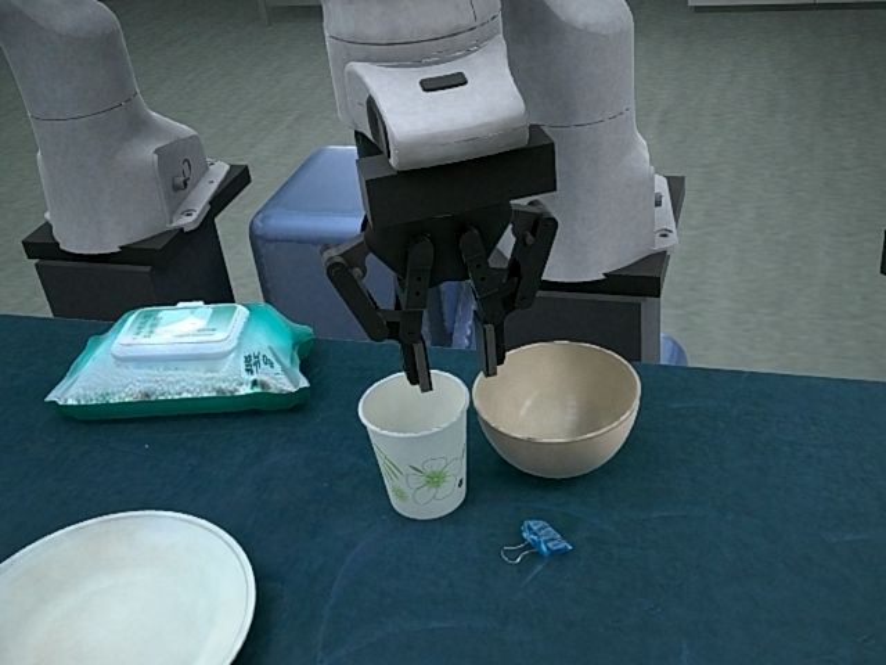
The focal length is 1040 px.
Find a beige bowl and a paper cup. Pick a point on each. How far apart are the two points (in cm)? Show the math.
Beige bowl: pixel (575, 410), depth ≈ 76.6 cm
Paper cup: pixel (392, 408), depth ≈ 71.9 cm
Difference across the image ≈ 13.3 cm
Depth difference = 76.6 - 71.9 = 4.7 cm
Distance = √(difference across the image² + depth difference²) = √(13.3² + 4.7²) = 14.1 cm
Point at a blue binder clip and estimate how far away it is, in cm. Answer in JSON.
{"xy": [548, 541], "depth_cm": 66.2}
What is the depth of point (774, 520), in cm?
67.0
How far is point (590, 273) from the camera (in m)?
0.91
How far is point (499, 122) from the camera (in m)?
0.46
